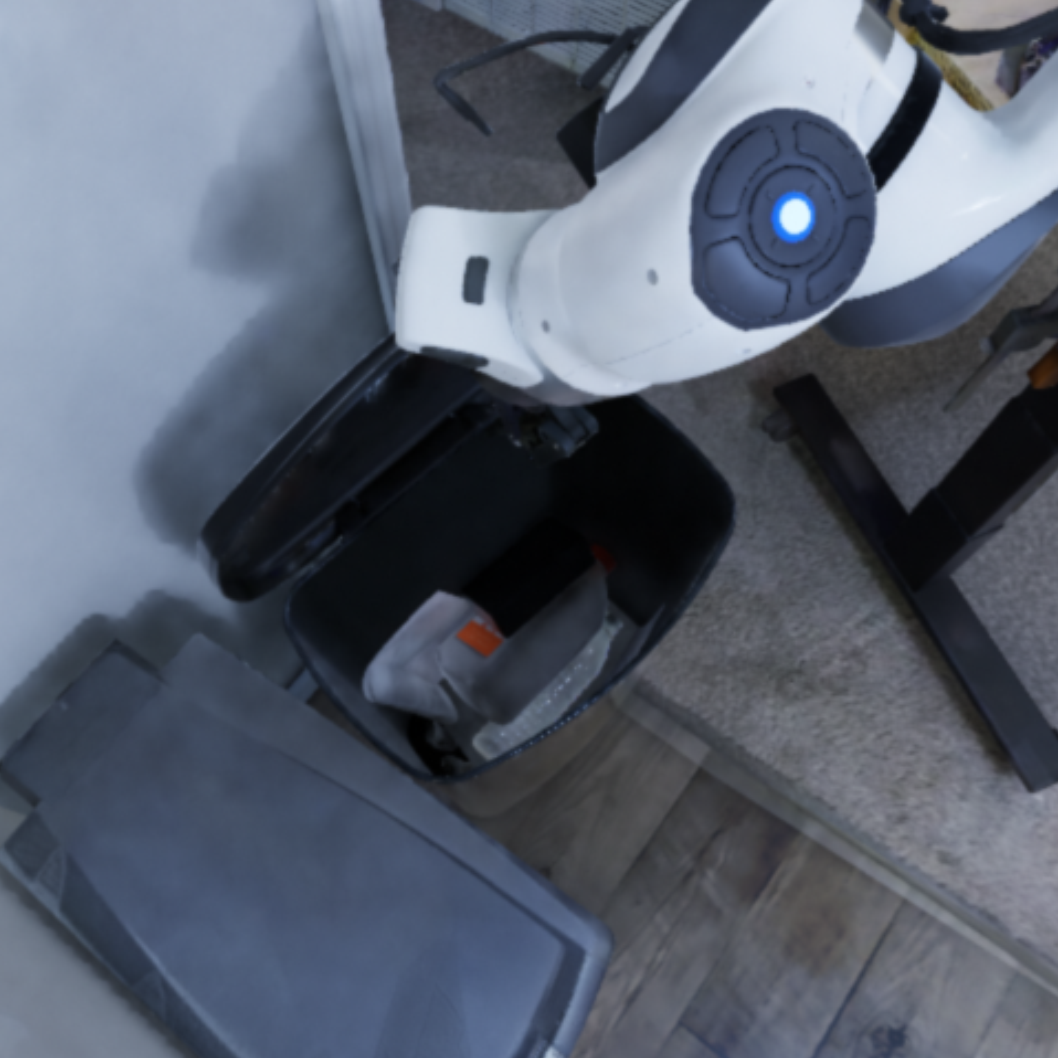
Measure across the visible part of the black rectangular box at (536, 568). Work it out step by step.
Real size ≈ 15.3 cm
Endpoints: (479, 618), (579, 532)
Size in pixels = √((579 - 479)² + (618 - 532)²) = 132 px
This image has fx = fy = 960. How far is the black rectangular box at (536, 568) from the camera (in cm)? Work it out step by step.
Distance from the camera = focal length · real size / size in pixels = 960 · 15.3 / 132 = 111.3 cm
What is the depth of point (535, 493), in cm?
109.8
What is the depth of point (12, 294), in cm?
60.8
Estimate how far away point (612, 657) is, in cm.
125.3
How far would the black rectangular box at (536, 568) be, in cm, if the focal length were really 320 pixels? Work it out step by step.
Distance from the camera = focal length · real size / size in pixels = 320 · 15.3 / 132 = 37.1 cm
